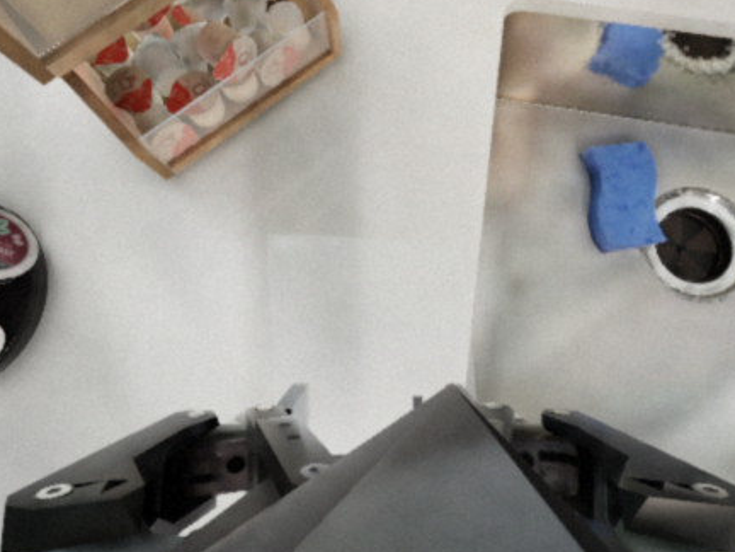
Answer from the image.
Operator: Not the pixel distance, the real one: how far is the blue sponge located at (616, 218) from the creamer cup located at (233, 57)? Answer in centimetres. Number only.
Robot: 41.1
Operator: Not the pixel distance, the real one: how far is pixel (555, 26) from pixel (412, 135)? Answer in centimetres. Number only.
Robot: 18.0
Operator: Not the pixel distance, the real one: how far is pixel (604, 53) from pixel (55, 421)? Answer in centimetres. Number only.
Robot: 54.5
Operator: Not the pixel distance, the real one: how far is pixel (529, 72) from pixel (647, 285)? Answer in centimetres. Number only.
Robot: 26.5
Operator: Which of these two is further from the camera: the creamer cup located at (233, 57), pixel (529, 72)?
Robot: pixel (529, 72)
Operator: I'm checking: pixel (55, 421) further than 17 cm from the camera? Write 1 for yes and 0 for no.
Robot: 1
Operator: From the viewpoint of this shot, is the blue sponge located at (616, 218) under 30 cm away? Write 1 for yes and 0 for no.
Robot: 0
